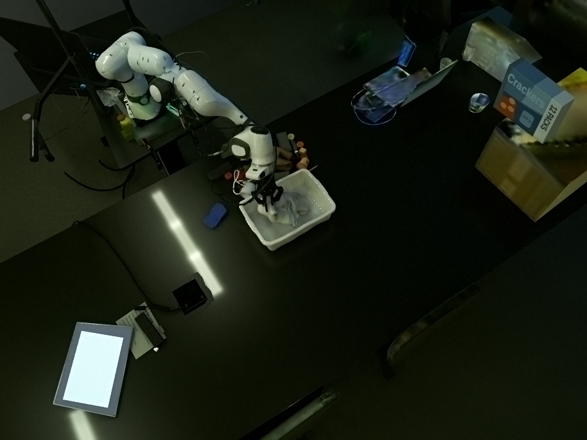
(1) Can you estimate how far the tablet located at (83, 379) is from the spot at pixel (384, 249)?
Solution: 1.30 metres
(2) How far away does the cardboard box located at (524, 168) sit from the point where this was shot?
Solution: 1.86 metres
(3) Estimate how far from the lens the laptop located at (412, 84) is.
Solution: 2.39 metres
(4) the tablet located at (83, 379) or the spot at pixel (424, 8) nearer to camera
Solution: The tablet located at (83, 379)
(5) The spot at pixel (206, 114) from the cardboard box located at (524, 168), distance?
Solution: 1.31 metres
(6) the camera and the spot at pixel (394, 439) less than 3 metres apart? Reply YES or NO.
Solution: YES
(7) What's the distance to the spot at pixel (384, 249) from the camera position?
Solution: 1.93 metres
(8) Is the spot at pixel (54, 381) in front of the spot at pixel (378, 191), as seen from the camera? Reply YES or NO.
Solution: YES
